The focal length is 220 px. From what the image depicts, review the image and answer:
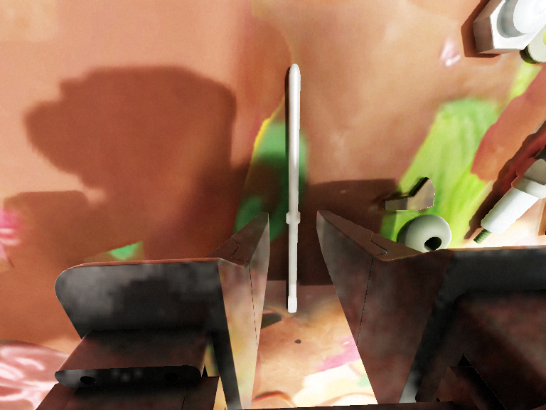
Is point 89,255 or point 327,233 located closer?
point 327,233

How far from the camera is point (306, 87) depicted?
9.2 centimetres

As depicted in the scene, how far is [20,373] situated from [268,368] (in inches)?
7.34

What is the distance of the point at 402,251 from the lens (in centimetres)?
6.3

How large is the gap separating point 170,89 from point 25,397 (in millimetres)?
273

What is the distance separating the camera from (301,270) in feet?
0.432

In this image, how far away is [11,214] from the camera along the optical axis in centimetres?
11.4

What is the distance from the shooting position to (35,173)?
0.105 m

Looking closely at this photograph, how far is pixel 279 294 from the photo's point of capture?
0.456 ft

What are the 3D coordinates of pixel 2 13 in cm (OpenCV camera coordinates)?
(-9.8, -6.9, 8.1)

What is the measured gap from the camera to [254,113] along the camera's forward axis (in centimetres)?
9.6

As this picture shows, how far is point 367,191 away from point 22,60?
155 millimetres

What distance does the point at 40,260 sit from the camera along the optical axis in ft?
0.412

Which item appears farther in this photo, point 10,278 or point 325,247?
point 10,278

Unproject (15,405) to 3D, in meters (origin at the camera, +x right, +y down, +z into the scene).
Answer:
(-0.215, 0.167, 0.185)

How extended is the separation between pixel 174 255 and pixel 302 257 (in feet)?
0.238

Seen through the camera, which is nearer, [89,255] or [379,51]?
[379,51]
